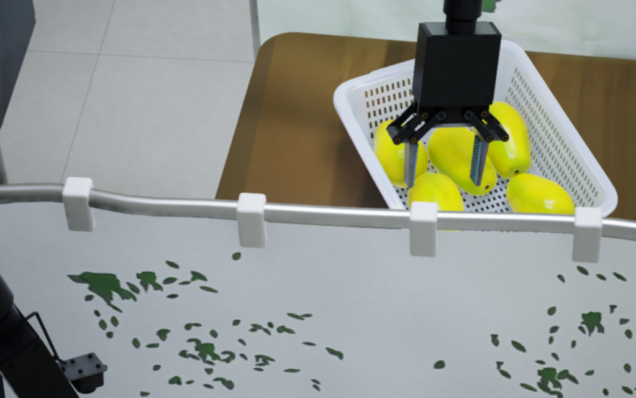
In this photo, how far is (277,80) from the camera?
269.9 cm

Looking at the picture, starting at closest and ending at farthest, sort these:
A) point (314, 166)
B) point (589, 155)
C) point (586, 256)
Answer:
point (586, 256) < point (589, 155) < point (314, 166)

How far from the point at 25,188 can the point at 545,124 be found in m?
1.039

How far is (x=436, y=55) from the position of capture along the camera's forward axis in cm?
234.4

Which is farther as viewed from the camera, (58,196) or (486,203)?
(486,203)

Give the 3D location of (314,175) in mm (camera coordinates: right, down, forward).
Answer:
(-4, -30, 2569)

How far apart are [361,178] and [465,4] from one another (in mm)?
338

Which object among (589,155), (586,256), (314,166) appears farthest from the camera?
(314,166)

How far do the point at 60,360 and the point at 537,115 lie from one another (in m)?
1.141

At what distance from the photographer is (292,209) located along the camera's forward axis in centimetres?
158.6

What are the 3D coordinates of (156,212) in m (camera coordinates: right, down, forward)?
(-0.131, 0.011, 1.598)

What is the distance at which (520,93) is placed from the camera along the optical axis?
100.70 inches

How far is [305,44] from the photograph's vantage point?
108.21 inches

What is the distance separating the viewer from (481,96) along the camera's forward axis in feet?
7.818

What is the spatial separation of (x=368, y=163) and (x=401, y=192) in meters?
0.110

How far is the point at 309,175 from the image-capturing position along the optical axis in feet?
8.431

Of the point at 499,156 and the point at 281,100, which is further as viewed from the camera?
the point at 281,100

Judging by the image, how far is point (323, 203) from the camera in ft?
8.312

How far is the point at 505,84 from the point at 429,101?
250 millimetres

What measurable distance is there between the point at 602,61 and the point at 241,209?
121.9cm

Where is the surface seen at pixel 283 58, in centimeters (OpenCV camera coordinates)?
(-4.8, -19.5, 273.1)

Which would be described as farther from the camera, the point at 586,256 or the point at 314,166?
the point at 314,166

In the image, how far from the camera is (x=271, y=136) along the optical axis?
8.606ft
